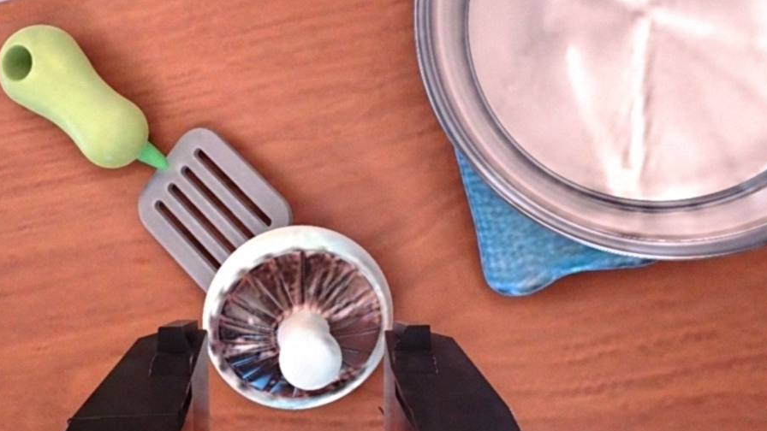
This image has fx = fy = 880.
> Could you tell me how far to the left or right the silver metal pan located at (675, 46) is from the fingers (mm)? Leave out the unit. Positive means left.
-83
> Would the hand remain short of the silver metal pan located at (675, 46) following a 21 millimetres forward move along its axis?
Yes
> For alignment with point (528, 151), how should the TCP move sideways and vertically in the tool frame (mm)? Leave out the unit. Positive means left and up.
[-52, 31]
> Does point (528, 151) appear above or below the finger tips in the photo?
Above
